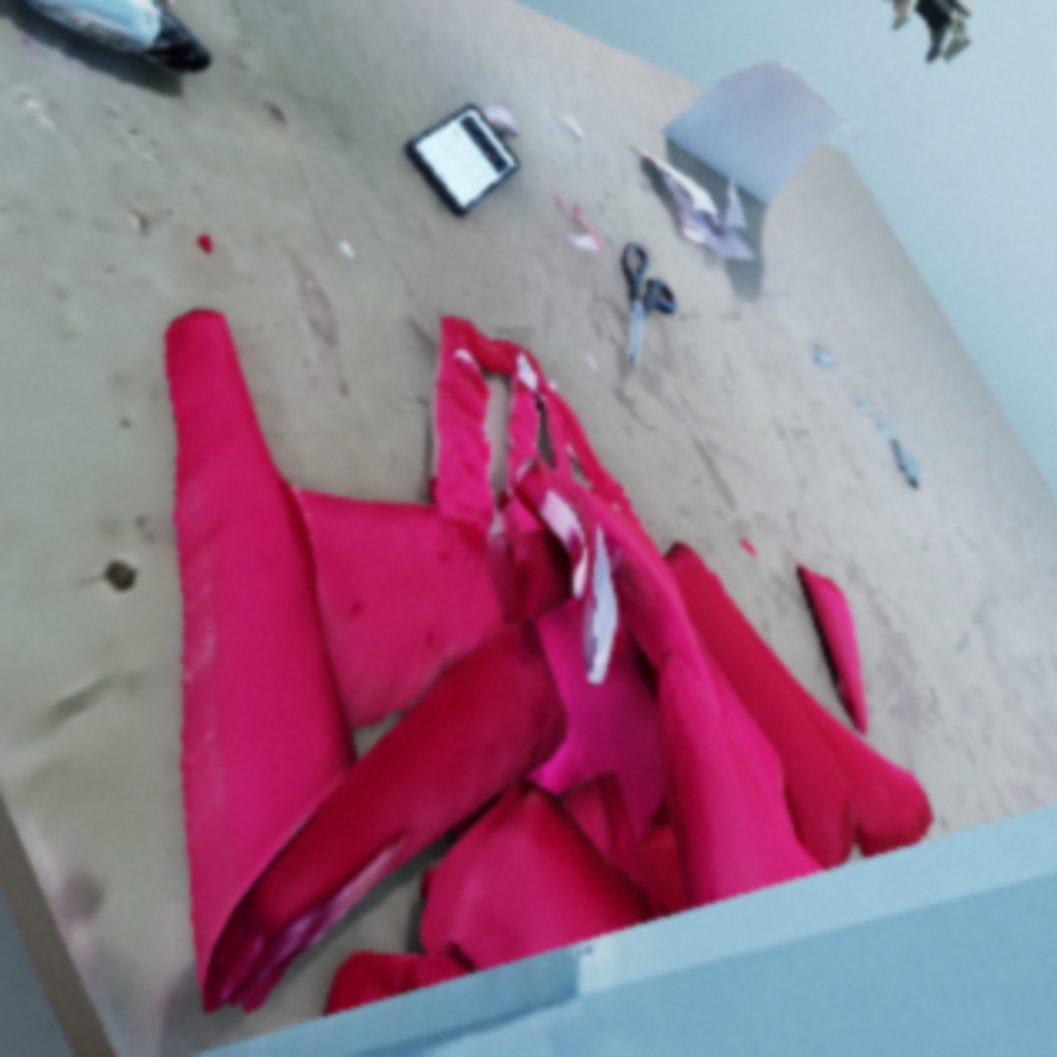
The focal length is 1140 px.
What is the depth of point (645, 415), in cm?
109.2
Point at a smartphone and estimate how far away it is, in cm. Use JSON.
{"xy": [465, 181], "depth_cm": 102.5}
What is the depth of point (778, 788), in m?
0.809
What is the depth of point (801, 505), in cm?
127.0
